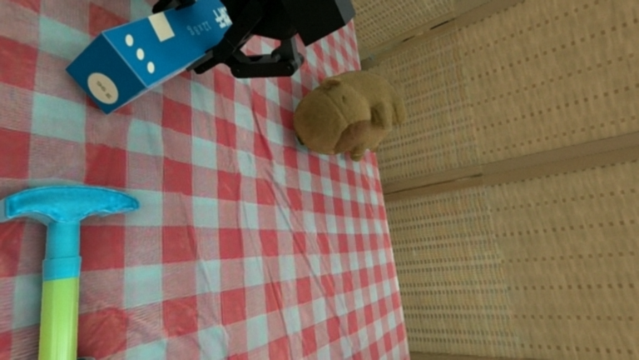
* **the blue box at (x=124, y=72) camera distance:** 20.8 cm.
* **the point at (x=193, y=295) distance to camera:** 28.1 cm.
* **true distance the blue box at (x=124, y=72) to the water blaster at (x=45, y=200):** 9.5 cm.
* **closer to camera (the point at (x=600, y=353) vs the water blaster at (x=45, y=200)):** The water blaster at (x=45, y=200).
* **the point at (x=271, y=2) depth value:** 22.1 cm.
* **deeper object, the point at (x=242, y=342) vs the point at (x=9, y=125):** The point at (x=242, y=342).
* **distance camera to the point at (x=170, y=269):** 26.9 cm.
